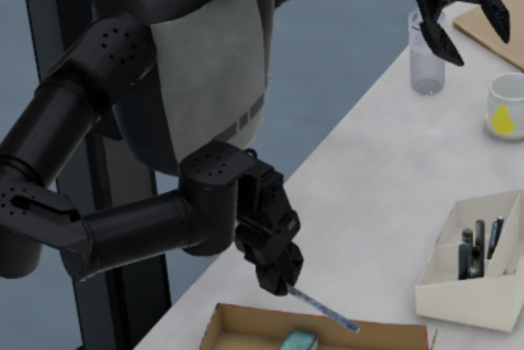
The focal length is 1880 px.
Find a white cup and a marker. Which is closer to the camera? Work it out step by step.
White cup: at (515, 102), depth ≈ 323.9 cm
Marker: at (338, 320), depth ≈ 267.0 cm
Compare the depths: 267.0 < 323.9
Closer: marker
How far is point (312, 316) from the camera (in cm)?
286.2
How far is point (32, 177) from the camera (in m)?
2.400
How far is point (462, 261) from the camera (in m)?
2.864
